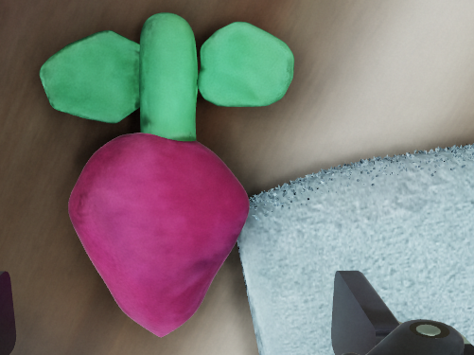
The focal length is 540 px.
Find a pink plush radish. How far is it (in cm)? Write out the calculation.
Position in the image: (157, 271)
Opposite edges: (100, 276), (184, 19)
Span in pixels = √((184 - 100)² + (276 - 19)²) = 270 px
Physical span ≈ 9.4 cm
Depth = focal length · physical span / span in pixels = 540 · 9.4 / 270 = 18.8 cm
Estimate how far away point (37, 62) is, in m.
0.201
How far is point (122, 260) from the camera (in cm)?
18.2
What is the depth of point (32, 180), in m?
0.213
